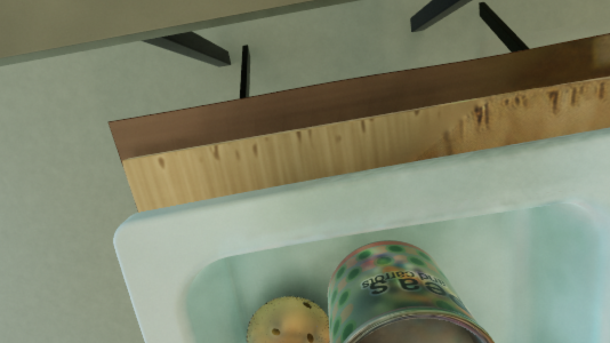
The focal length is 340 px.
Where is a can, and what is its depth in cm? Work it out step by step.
Position in the image: (367, 276)
Edge pixels: (328, 309), (446, 276)
Span in the image = sqrt((446 - 328)^2 + (309 - 276)^2) = 123 px
True span ≈ 5.5 cm
Distance = focal length * true span / span in the image = 340 * 5.5 / 123 = 15.2 cm
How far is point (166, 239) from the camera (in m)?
0.153
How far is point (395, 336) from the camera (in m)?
0.129
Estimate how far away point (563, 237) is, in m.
0.186
